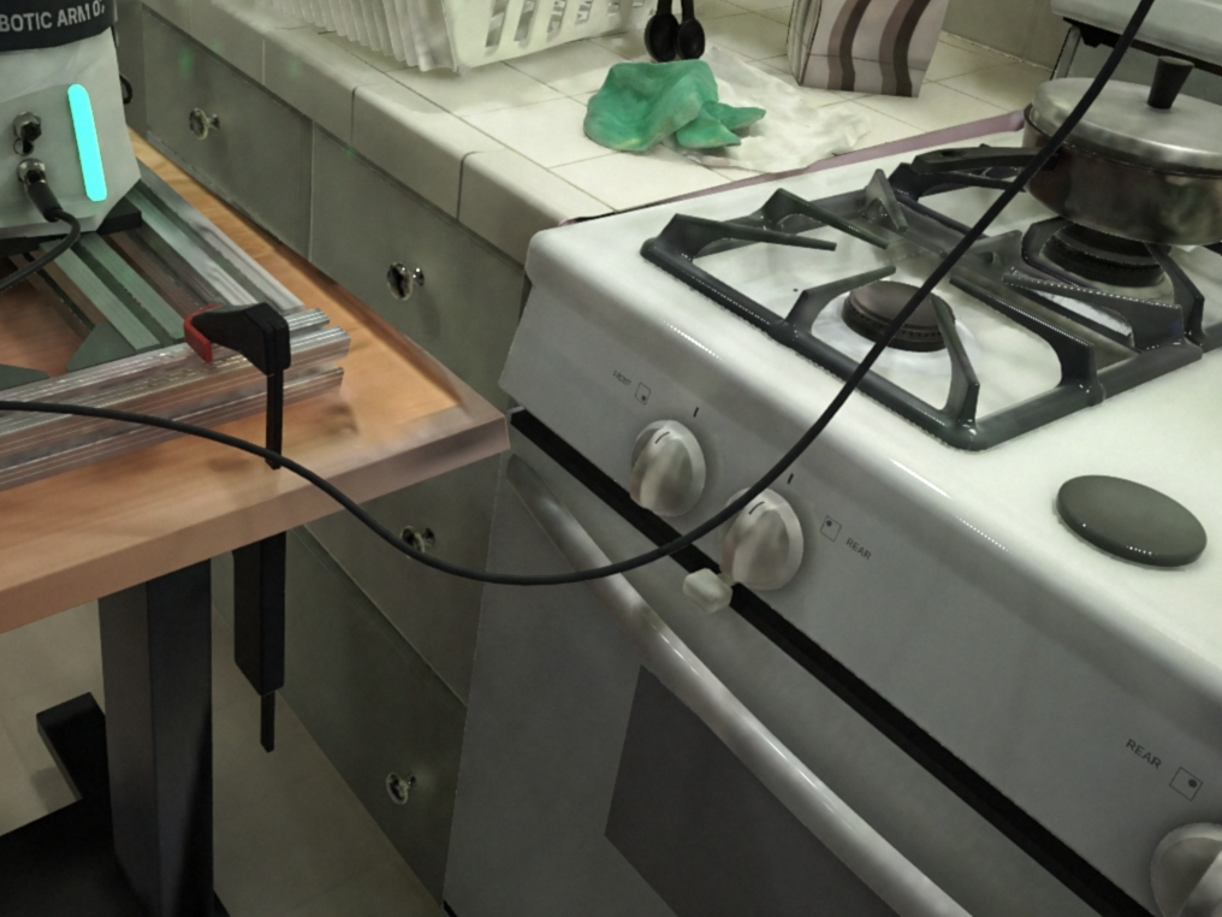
**Question:** Quick one: is the stove knob near (674, 480) under 2 centimeters wide?
**Answer:** nope

**Question:** What's the depth to the stove knob near (674, 480)? (in cm) A rough figure will do.
**Answer:** Its depth is about 76 centimeters.

**Question:** How much distance separates the camera from the green cloth near (664, 107)? (in cm) A rough figure will do.
**Answer:** Approximately 100 centimeters.

